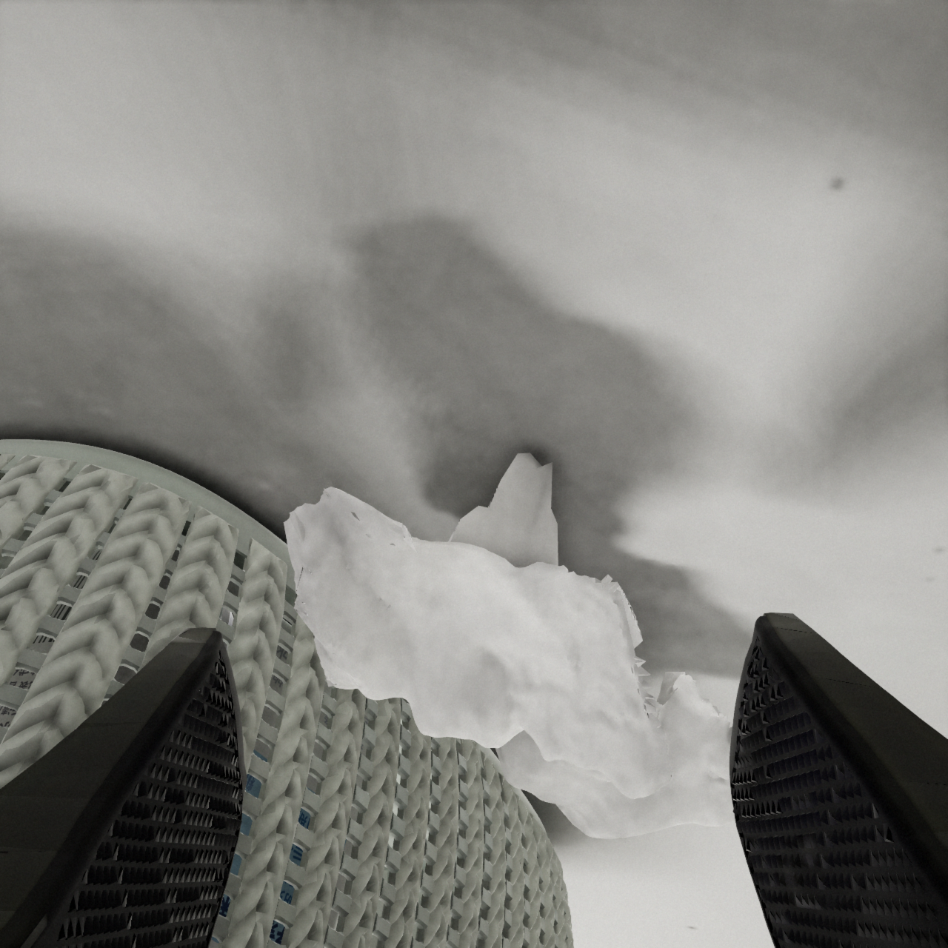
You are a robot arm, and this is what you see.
According to the wrist camera, the point at (758,936) sits relative to the claw's center line at 16.2 centimeters down.
According to the wrist camera, the point at (213,100) sits relative to the claw's center line at 6.0 centimeters up.
Measured at the fingertips, my distance to the point at (913,646) is 7.2 centimeters.
The left/right gap between the gripper fingers and the point at (213,100) measures 2.6 centimeters left.
